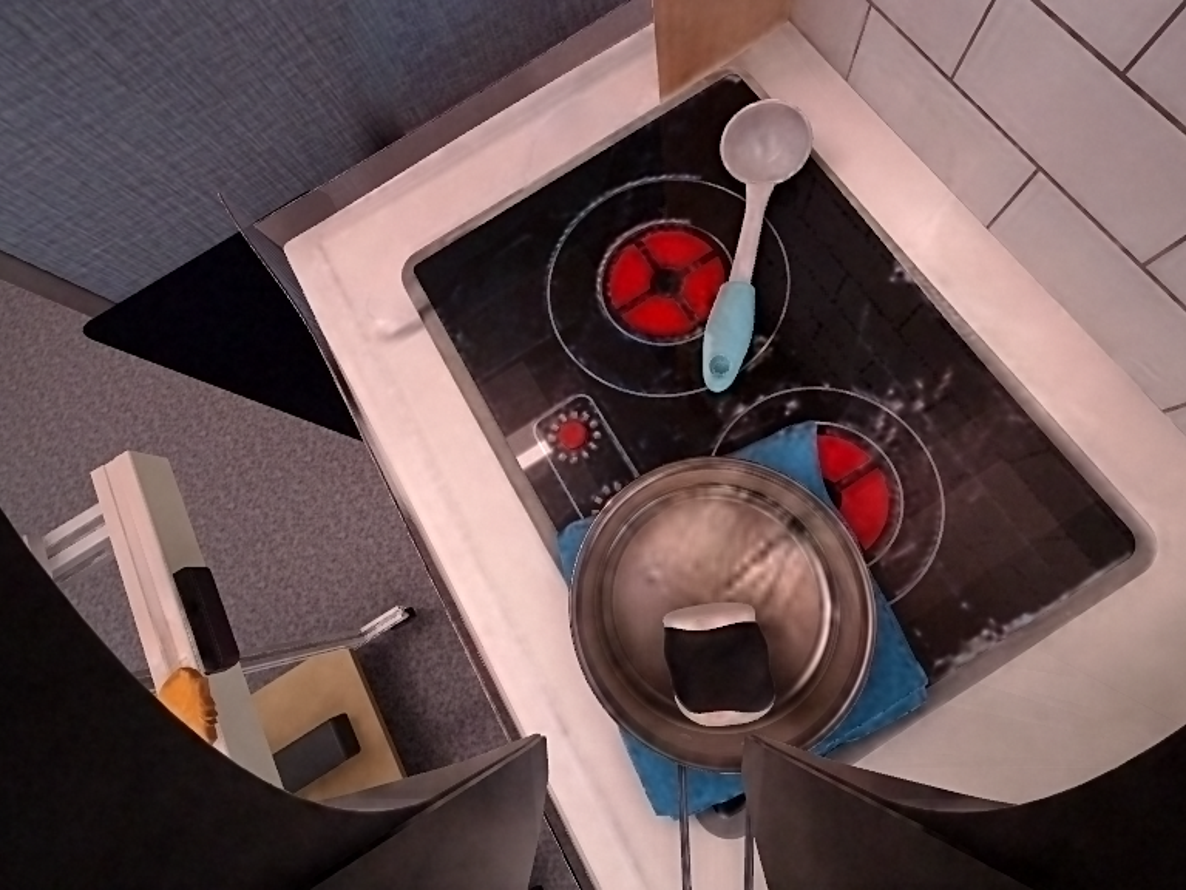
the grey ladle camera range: 23.2 centimeters
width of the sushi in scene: 3.3 centimeters
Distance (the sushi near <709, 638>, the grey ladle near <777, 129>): 21.6 centimeters
